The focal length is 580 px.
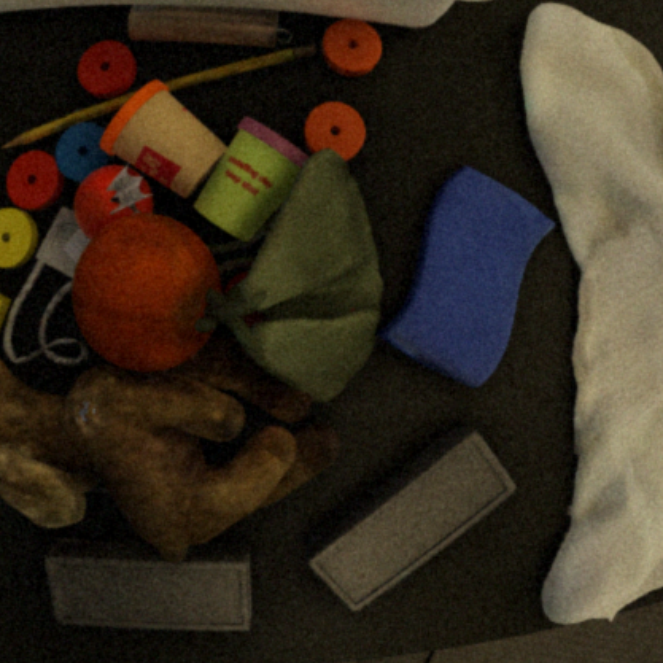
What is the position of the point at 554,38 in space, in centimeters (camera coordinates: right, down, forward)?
(13.3, -17.7, 30.2)

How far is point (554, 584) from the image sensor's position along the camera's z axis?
341mm

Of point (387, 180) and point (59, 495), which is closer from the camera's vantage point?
point (59, 495)

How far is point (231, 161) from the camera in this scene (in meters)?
0.285

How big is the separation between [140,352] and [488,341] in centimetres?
19.2

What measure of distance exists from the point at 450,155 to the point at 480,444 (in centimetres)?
17.2

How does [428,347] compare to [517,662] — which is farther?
[517,662]

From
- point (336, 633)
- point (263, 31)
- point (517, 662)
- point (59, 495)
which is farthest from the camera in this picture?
point (517, 662)

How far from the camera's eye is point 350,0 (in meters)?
0.284

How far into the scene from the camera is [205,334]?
280mm

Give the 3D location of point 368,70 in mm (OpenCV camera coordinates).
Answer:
(22, -154, 320)

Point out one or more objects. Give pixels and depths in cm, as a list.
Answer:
- brown plush toy [132,409]: 27.6 cm
- modelling clay tub [240,193]: 28.4 cm
- white cloth [636,166]: 31.4 cm
- plush radish [145,283]: 24.9 cm
- blue sponge [501,234]: 32.5 cm
- grey block [155,592]: 30.9 cm

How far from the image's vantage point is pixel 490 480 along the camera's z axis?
0.327m

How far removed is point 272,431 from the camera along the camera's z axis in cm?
29.3

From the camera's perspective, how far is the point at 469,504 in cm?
32.7

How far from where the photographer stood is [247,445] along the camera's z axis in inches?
11.56

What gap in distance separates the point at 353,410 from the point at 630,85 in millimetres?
283

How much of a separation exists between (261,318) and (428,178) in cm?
12.9
